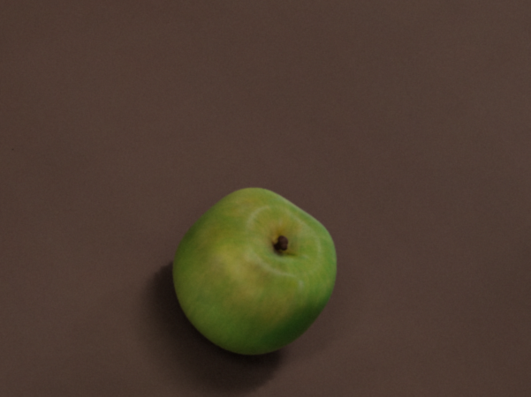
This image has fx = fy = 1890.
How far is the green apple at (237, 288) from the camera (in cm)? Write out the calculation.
Actual size ≈ 8.3 cm
Edges: (197, 329), (310, 216)
Size in pixels = √((310 − 197)² + (329 − 216)²) = 160 px
Distance = focal length × actual size / size in pixels = 1890 × 8.3 / 160 = 98.0 cm
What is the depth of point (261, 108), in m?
1.129
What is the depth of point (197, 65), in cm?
112.3
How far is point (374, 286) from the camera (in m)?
1.080
